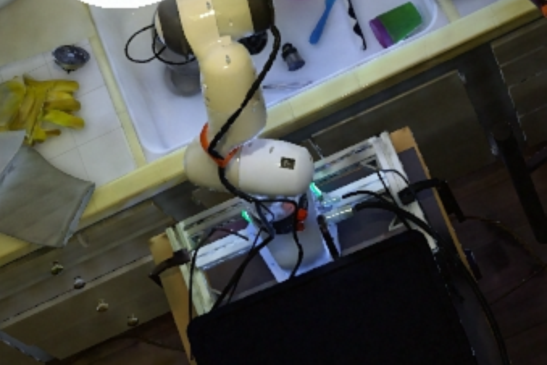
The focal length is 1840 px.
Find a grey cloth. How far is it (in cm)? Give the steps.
Position in the image: (25, 192)
Edge pixels: (10, 235), (47, 161)
Span in pixels = √((47 - 10)² + (235 - 161)²) = 83 px
Physical span ≈ 18.3 cm
Distance from the camera = focal length · physical span / span in pixels = 1840 · 18.3 / 83 = 405.7 cm
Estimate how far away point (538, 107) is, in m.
4.353
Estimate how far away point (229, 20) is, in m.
3.320
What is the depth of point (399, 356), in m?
3.516
